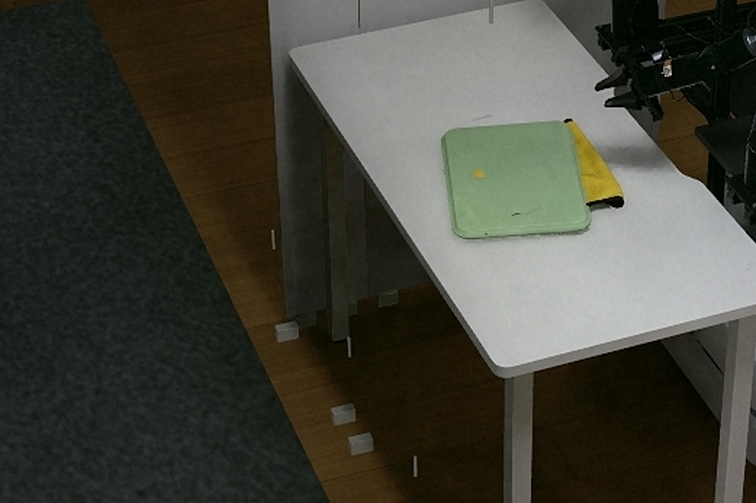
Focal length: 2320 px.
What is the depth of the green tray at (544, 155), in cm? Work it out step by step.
True span ~ 25.8 cm
Edge pixels: (447, 185), (580, 174)
Span in the image = sqrt((580 - 447)**2 + (185 - 174)**2) = 133 px
Depth = focal length * true span / span in the image = 2320 * 25.8 / 133 = 450.0 cm
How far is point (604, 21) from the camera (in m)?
5.29
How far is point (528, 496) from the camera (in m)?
4.28
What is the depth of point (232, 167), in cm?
589.1
